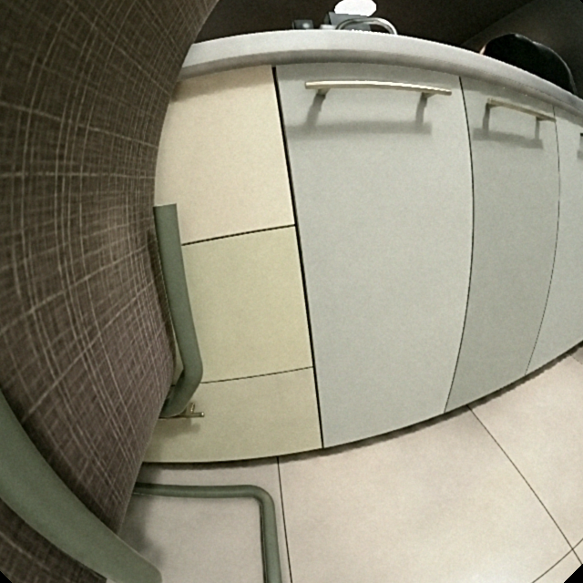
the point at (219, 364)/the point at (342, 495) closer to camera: point at (219, 364)
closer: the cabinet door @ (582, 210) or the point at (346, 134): point at (346, 134)
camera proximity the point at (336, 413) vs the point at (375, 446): point at (336, 413)
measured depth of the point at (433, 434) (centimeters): 60.4
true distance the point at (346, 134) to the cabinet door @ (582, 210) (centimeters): 67.4
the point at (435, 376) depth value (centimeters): 50.8
